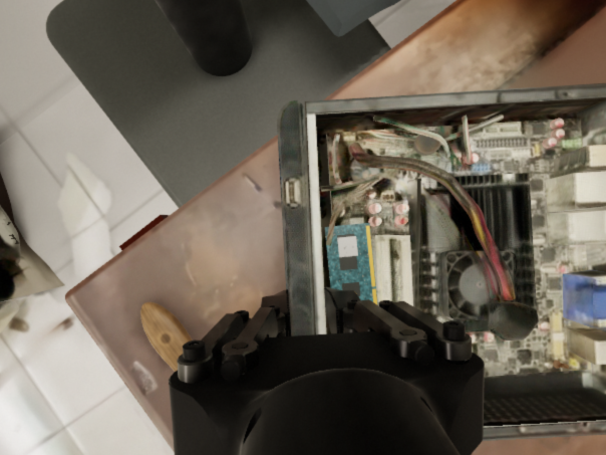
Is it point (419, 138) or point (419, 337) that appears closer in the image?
point (419, 337)

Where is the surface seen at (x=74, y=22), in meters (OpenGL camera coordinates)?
(-0.479, 0.430, -0.820)

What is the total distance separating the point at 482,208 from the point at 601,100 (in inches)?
4.05

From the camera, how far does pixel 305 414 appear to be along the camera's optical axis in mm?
76

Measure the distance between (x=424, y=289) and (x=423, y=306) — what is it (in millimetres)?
11

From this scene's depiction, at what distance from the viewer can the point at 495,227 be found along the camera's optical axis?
250 mm

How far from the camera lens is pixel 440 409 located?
0.100 metres

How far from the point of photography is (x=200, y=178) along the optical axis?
82.2 centimetres

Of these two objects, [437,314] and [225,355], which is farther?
[437,314]

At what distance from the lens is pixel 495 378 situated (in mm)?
277

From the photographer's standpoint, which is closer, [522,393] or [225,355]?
[225,355]

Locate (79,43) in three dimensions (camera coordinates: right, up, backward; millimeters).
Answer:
(-468, 385, -821)

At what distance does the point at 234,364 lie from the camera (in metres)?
0.110

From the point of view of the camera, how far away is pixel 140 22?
0.820m

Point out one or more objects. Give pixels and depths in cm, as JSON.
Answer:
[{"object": "wooden handled brush", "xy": [165, 323], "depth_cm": 26.9}]

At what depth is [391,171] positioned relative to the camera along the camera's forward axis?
0.266m

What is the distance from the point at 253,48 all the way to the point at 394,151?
66.3 cm

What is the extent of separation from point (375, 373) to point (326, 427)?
0.023 meters
